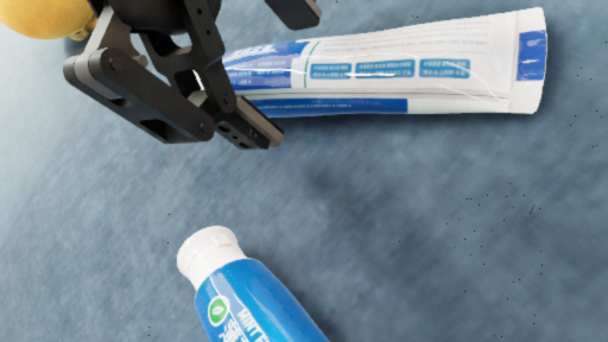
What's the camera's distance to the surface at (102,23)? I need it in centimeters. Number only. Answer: 21.1
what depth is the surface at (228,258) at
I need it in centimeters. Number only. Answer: 25.7
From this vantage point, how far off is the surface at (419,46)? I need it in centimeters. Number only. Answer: 25.8
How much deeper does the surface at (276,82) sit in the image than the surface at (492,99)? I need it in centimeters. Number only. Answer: 5.0
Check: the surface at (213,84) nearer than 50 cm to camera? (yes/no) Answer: Yes.
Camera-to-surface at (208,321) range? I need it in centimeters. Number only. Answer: 23.9
